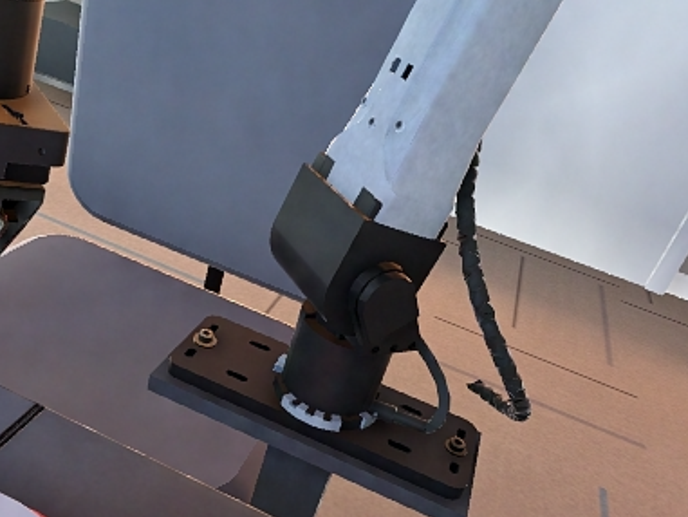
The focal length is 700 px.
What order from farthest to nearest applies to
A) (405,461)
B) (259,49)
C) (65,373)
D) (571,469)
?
1. (571,469)
2. (259,49)
3. (65,373)
4. (405,461)

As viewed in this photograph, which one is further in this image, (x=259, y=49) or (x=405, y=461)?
(x=259, y=49)

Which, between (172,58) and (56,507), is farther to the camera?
(172,58)

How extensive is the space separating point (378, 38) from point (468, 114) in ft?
1.781

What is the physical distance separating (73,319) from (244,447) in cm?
30.1

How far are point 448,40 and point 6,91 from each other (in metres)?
0.195

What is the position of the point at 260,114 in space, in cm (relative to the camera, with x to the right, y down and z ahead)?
(-11.1, -19.0, 93.5)

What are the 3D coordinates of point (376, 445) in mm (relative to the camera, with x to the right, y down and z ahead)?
(19, 113, 425)

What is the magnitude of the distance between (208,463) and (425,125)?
0.534m

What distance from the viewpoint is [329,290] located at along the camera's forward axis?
1.176 ft

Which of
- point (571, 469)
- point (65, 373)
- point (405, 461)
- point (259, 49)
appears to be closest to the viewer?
point (405, 461)

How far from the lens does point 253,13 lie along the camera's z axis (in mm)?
888

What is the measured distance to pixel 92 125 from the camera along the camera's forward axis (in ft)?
3.307

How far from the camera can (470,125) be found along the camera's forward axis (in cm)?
35.8

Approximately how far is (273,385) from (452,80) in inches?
8.59

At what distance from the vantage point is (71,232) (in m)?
1.950

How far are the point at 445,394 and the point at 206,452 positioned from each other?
0.421 metres

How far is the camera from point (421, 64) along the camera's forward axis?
0.342 m

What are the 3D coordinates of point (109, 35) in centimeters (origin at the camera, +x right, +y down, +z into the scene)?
(-32.1, -30.4, 94.9)

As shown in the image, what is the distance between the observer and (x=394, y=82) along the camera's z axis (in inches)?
13.89

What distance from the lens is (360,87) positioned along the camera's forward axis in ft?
2.914

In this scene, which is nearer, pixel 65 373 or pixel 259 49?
pixel 65 373

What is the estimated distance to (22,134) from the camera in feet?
0.723
